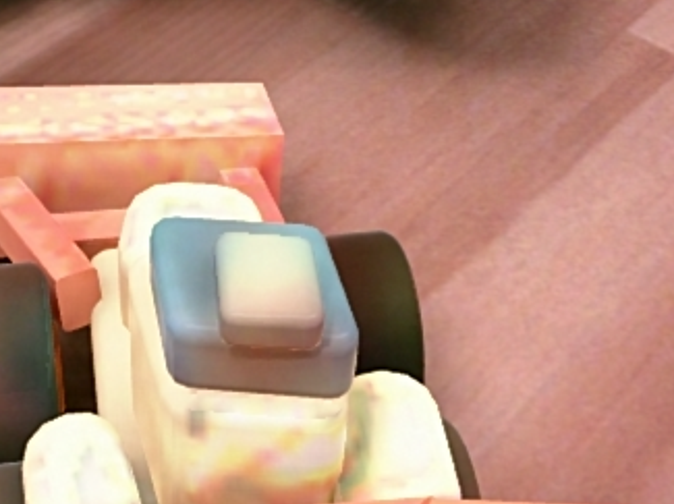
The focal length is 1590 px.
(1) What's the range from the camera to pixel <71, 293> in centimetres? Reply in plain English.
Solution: Depth: 24.7cm.
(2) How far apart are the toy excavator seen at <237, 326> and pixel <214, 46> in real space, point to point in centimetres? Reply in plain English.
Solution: Roughly 16.4cm.
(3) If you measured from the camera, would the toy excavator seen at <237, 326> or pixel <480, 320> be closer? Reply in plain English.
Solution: The toy excavator seen at <237, 326> sits closer.
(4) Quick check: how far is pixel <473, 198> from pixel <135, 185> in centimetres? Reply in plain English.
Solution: Around 7.2cm, point to point.
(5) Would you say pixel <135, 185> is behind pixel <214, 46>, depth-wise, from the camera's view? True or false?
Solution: false
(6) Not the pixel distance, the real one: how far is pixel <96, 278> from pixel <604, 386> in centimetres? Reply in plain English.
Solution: Estimated: 9.3cm.
